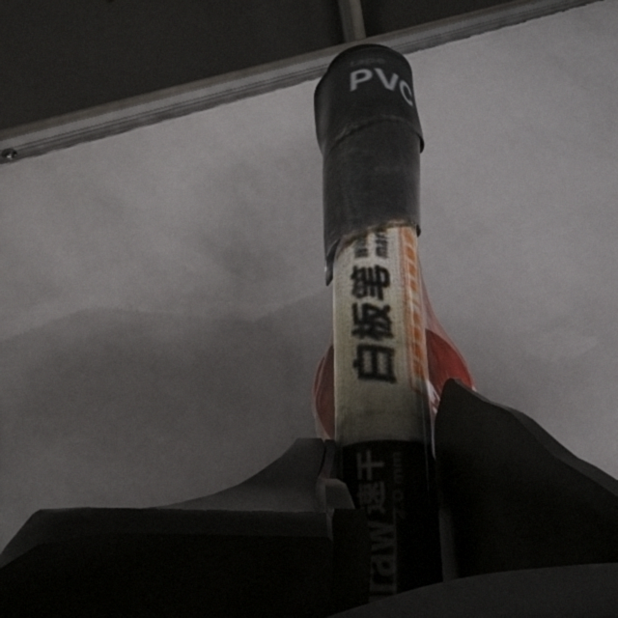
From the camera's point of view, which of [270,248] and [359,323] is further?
[270,248]

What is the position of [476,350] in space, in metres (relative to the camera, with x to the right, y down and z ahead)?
(0.051, 0.013, 0.205)

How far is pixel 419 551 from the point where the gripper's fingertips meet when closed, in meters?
0.02

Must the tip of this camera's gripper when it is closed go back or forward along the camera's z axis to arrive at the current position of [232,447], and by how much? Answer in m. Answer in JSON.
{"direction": "forward", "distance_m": 0.064}

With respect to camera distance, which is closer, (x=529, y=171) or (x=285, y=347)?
(x=285, y=347)

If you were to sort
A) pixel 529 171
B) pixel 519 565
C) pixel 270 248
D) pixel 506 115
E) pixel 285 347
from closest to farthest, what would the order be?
pixel 519 565
pixel 285 347
pixel 270 248
pixel 529 171
pixel 506 115

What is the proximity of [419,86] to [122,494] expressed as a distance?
0.715 ft

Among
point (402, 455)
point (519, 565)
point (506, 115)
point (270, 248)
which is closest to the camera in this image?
point (519, 565)

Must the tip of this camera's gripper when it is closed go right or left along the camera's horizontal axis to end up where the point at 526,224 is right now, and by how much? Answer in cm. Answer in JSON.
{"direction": "right", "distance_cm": 6.8}

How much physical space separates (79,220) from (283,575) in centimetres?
20.3

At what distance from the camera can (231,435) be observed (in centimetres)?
17.7

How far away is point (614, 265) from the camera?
236 mm

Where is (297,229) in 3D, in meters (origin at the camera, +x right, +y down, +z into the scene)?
(-0.004, -0.027, 0.229)

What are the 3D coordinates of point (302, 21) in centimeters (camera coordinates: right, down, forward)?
(-0.9, -43.5, 101.0)

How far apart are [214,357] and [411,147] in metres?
0.09

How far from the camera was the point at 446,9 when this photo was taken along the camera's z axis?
1149 millimetres

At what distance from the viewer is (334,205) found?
0.12 metres

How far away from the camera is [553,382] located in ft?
0.66

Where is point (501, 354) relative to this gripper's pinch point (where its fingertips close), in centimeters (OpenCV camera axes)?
(4.8, -1.6, 9.4)

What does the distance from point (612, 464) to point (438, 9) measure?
111.5 cm

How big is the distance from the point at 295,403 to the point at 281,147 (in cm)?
11.4

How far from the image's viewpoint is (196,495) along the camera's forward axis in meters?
0.17

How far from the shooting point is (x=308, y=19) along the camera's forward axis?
1.01 metres

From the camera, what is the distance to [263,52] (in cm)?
98.9

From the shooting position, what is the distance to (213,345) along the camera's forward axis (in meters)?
0.20

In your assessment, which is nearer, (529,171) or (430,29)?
(529,171)

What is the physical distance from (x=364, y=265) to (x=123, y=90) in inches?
34.37
